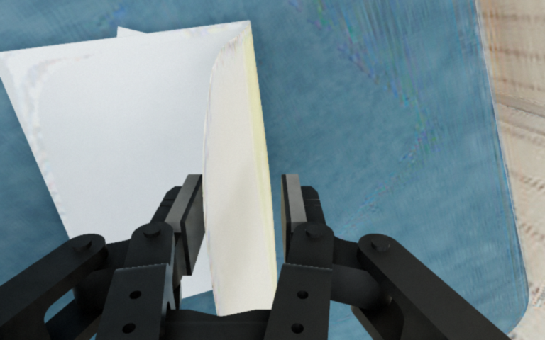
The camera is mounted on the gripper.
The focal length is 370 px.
Counting only the direction the gripper points, the spot at pixel column 226, row 116 is ahead of the jaw tips by 2 centimetres.
Aligning the claw with the spot at pixel column 226, row 116 in the gripper frame takes 1 centimetre left and 3 centimetres up.
In the gripper's forward direction, the gap from the tips to the spot at pixel column 146, row 169 measures 10 centimetres.
The TCP must translate sideways to align with the spot at pixel column 146, row 169, by 8 centimetres left.
Distance from the fingertips to the spot at pixel column 248, row 106: 7 centimetres.
